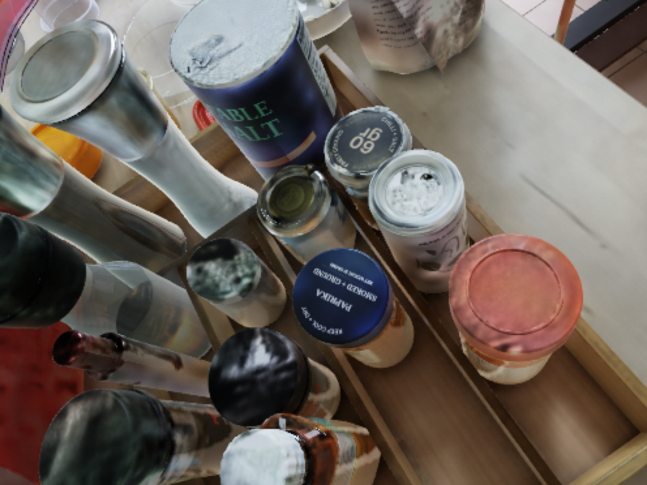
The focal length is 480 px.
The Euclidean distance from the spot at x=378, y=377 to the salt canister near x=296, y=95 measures 193 mm.
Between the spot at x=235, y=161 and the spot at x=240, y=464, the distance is 299 mm.
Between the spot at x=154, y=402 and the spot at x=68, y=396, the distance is 150 mm.
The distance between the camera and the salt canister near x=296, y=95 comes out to 302 mm.
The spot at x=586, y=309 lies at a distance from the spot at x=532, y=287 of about 136 mm.
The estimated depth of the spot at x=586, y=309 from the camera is 309 mm.
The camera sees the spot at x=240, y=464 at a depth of 184 mm.
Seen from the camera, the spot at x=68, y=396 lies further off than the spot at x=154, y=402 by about 109 mm.
